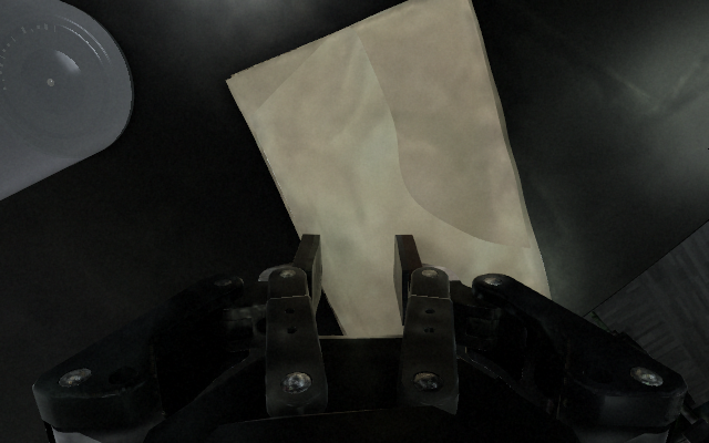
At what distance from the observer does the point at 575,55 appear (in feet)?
0.629

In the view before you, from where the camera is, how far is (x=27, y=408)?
255mm

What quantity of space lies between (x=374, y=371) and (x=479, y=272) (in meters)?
0.135

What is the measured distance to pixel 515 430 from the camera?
0.267 ft

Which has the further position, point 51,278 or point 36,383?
point 51,278

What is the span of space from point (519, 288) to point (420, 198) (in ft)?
0.285

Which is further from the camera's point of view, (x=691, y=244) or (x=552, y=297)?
(x=691, y=244)

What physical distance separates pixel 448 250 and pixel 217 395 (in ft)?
0.485

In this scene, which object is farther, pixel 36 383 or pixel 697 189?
pixel 697 189

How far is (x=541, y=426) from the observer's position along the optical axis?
3.24 inches

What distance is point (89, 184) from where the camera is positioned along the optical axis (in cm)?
21.2

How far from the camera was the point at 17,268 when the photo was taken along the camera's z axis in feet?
0.744

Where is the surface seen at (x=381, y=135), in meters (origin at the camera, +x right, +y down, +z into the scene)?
(0.012, -0.039, 0.199)

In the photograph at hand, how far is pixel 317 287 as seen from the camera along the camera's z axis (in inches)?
6.43

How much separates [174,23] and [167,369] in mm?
146

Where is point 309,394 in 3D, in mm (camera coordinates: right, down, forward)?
(-8, 32, 81)

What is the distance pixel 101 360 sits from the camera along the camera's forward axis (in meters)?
0.097
